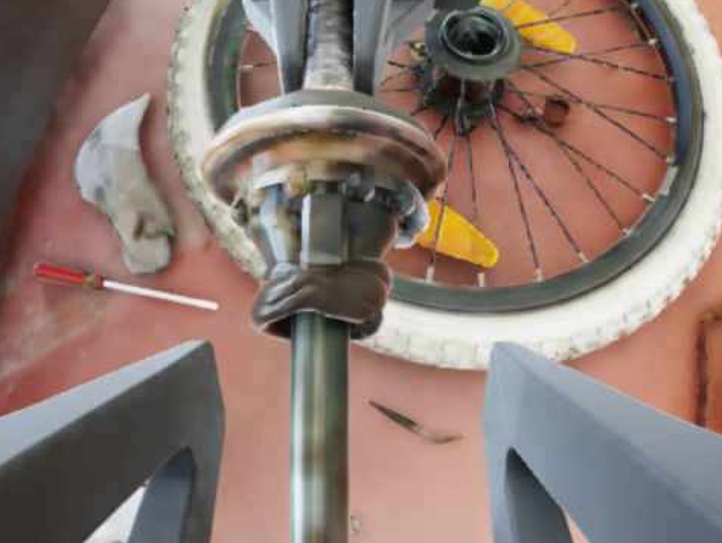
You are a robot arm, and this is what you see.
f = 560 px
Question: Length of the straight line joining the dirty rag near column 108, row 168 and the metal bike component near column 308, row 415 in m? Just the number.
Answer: 0.311

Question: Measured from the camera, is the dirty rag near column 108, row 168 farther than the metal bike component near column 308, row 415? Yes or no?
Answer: Yes.

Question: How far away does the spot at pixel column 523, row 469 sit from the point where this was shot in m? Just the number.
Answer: 0.061

